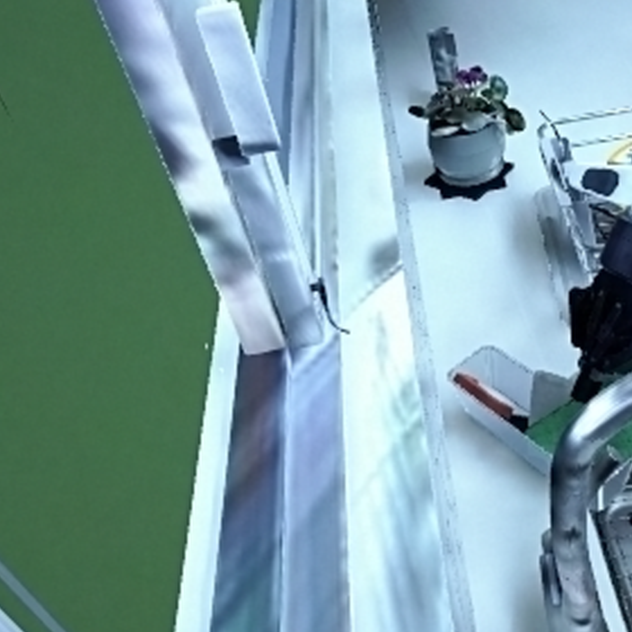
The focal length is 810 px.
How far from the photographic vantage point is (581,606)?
0.605 metres

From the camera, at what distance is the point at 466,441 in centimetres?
91.3

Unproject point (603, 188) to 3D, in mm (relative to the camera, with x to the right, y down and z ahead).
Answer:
(247, -109, 668)

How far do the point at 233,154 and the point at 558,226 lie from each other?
2.602ft

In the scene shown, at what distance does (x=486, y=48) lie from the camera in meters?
1.653

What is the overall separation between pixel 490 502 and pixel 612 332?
24.9cm

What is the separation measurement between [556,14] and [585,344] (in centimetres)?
122.0

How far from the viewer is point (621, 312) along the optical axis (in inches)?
27.00

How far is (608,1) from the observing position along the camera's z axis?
1.694 meters

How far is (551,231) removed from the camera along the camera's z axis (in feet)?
3.764

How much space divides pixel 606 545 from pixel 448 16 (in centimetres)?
127.3

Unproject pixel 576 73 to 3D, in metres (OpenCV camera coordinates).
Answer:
(0.497, -0.463, 1.488)

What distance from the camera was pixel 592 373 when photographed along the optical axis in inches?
28.24

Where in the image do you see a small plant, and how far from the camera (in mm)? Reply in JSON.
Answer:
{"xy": [472, 159], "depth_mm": 1226}

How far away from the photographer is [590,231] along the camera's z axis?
1017mm
